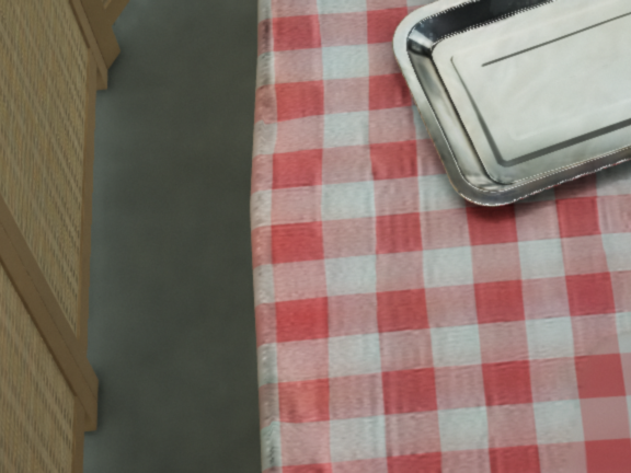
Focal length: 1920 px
Estimate the distance between the camera and the point at <64, 419>. (Unit: feet) Just the number.
6.4
how far away is the point at <64, 419> from the point at <0, 301>
(Unit: feet) Just the number.
0.8
Camera distance of the point at <221, 131>, in feet? Just the number.
7.5
So how far is the point at <112, 242> from the point at <539, 308>, in feet? Just the number.
3.4
So is the point at <112, 242> further from the camera than 4.6 feet, would you say?
Yes
